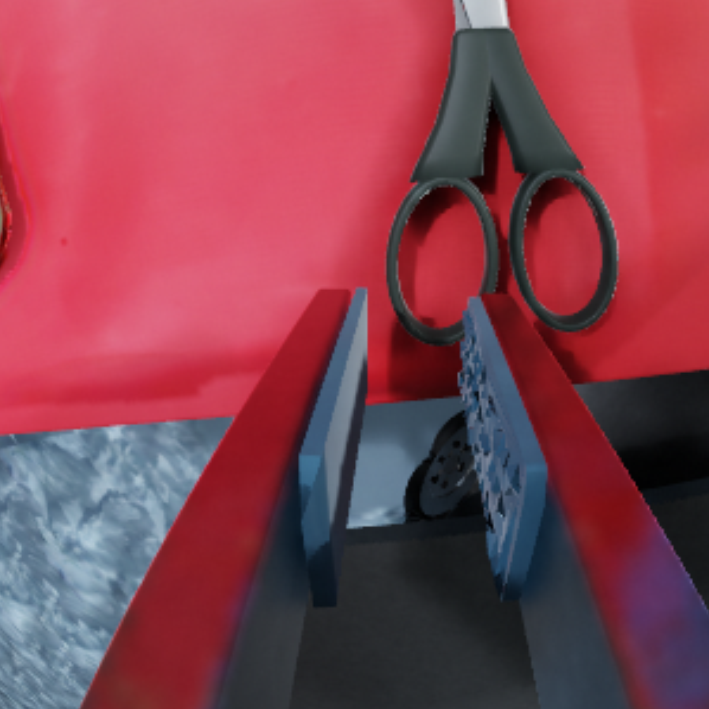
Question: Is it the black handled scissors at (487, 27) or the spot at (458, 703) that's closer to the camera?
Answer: black handled scissors at (487, 27)

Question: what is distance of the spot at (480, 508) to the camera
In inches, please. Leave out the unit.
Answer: 13.3

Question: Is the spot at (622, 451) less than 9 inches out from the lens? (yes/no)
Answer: no

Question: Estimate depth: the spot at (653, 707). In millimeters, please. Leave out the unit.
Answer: 20

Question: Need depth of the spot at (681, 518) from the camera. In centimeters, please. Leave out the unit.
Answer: 17.2

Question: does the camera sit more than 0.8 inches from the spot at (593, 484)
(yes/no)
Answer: yes

